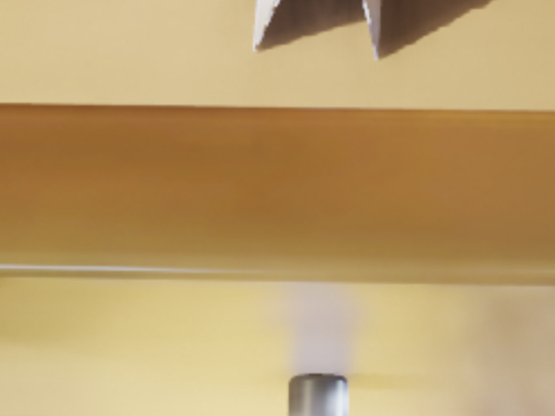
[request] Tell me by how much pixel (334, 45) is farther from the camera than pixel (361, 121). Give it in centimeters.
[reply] 12.2 cm
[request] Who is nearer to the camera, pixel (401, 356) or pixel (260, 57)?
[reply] pixel (401, 356)
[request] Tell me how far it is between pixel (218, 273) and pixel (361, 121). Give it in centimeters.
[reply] 1.8 cm
